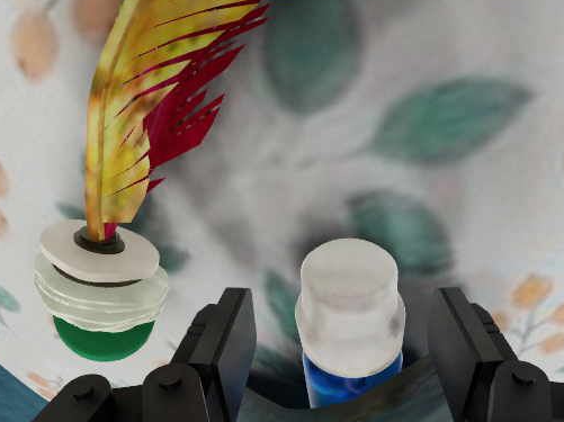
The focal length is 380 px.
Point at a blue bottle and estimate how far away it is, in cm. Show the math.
Pixel: (347, 330)
Edges: (298, 328), (405, 310)
Size in the image = sqrt((405 - 298)**2 + (328 - 310)**2) = 109 px
Actual size ~ 3.2 cm
Distance = focal length * actual size / size in the image = 380 * 3.2 / 109 = 11.2 cm
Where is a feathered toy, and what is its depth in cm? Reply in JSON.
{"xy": [110, 301], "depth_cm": 8.7}
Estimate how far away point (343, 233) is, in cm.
12.0
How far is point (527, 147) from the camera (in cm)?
9.9
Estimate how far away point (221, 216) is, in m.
0.116
